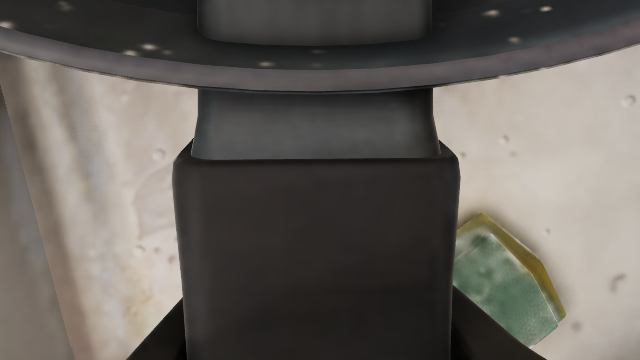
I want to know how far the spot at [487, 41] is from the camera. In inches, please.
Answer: The spot at [487, 41] sits about 3.1 in away.
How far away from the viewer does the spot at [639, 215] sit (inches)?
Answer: It's roughly 13.3 in from the lens.
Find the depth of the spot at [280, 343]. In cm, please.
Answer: I'd estimate 8.0 cm.
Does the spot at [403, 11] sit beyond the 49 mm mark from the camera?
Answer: yes
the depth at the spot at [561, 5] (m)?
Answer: Around 0.085 m.
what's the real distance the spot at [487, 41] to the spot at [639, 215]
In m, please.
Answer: About 0.302 m.
